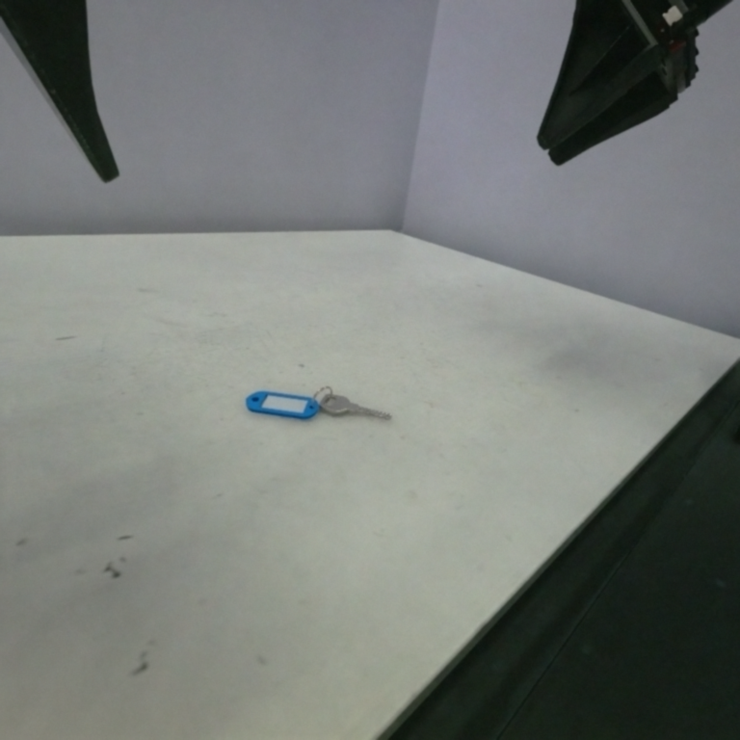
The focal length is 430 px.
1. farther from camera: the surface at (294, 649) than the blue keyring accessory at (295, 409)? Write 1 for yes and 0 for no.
0
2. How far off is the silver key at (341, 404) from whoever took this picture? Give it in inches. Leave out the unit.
11.8
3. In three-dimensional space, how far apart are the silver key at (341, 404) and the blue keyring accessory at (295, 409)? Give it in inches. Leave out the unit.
1.3
